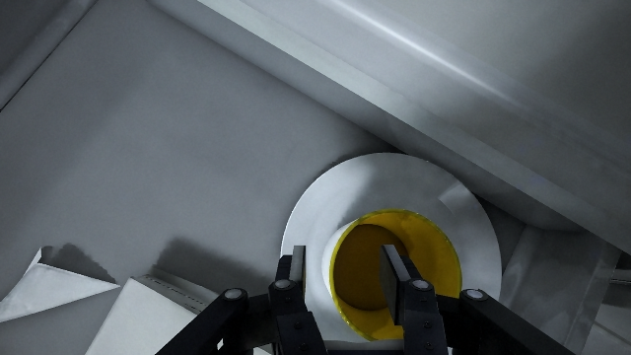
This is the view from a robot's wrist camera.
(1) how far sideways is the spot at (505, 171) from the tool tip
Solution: right: 110 mm
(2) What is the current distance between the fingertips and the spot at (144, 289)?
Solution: about 161 mm
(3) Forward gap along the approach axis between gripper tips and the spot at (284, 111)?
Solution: about 167 mm
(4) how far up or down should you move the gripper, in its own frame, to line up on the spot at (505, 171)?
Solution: up: 38 mm
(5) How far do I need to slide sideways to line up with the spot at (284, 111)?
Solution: left: 45 mm
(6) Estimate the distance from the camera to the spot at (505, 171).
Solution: about 219 mm
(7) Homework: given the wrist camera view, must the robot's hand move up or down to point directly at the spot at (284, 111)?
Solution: up
